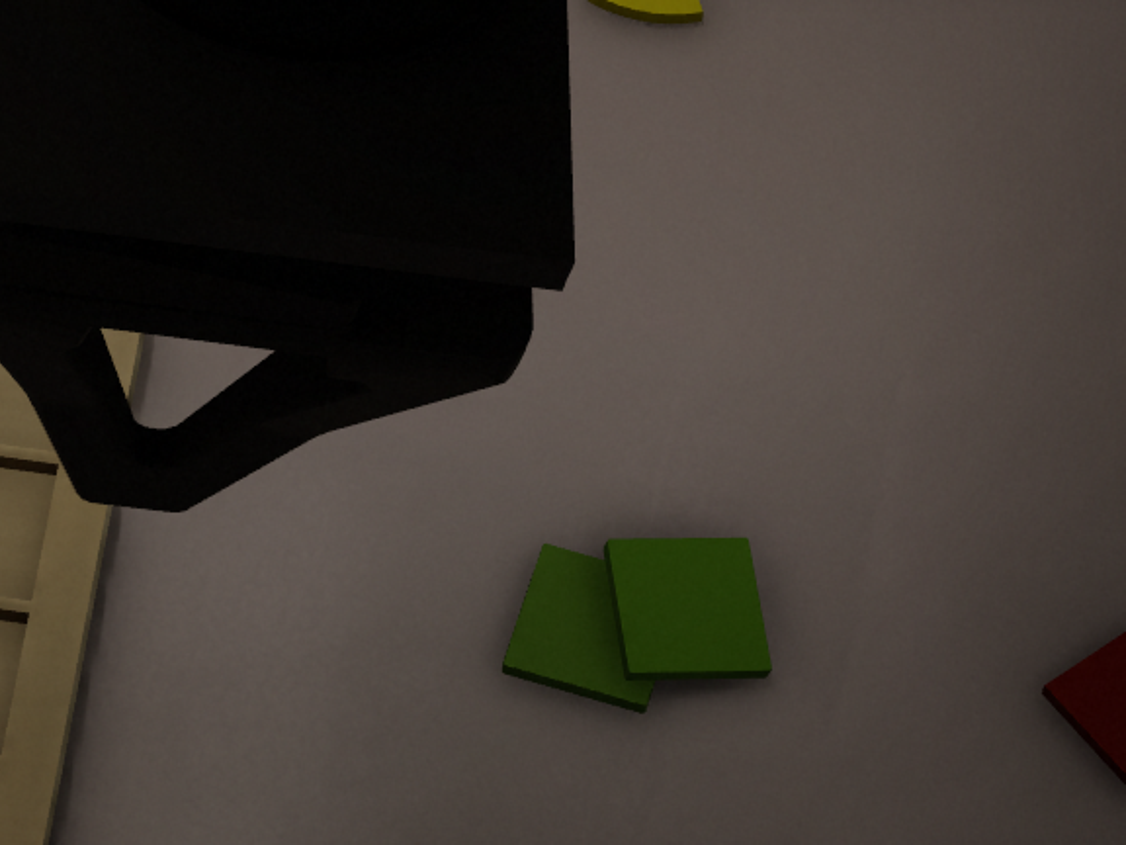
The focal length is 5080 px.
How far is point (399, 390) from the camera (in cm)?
59.7
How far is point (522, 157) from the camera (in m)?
0.564
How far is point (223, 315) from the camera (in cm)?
57.7
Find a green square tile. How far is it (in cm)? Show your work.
Pixel: (712, 587)
Endpoints: (613, 609), (760, 606)
Span in pixels = sqrt((760 - 613)^2 + (609 - 606)^2) = 147 px
True span ≈ 2.5 cm
Depth = focal length * true span / span in pixels = 5080 * 2.5 / 147 = 86.4 cm
